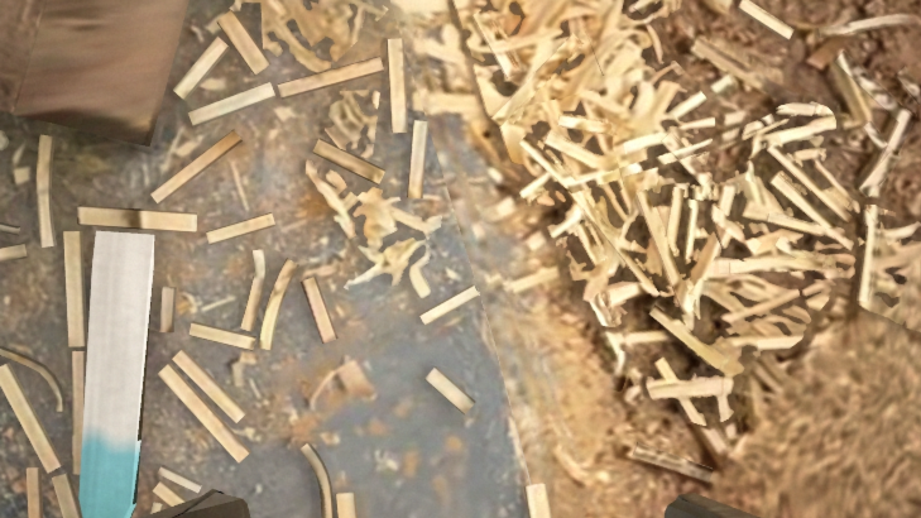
Lining my fingers up with the spot at <97, 252> takes a sideways move of 6.0 inches left.
Straight-line range from the fingertips to the spot at <153, 71>: 11.0 inches.
To line up with the spot at <119, 262>, the gripper must shift left.
